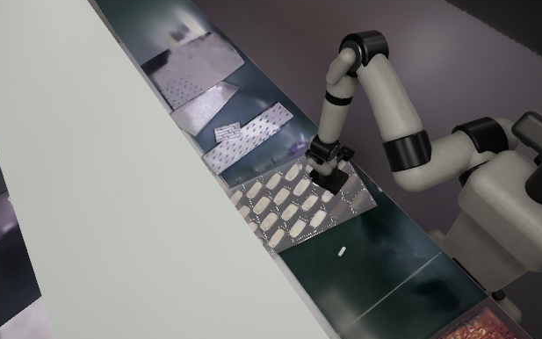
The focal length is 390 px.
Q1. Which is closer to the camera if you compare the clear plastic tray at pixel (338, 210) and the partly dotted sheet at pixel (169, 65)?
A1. the clear plastic tray

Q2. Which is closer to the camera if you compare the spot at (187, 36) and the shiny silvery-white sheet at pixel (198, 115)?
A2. the shiny silvery-white sheet at pixel (198, 115)

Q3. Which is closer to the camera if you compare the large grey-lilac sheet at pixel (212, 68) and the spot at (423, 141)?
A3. the spot at (423, 141)

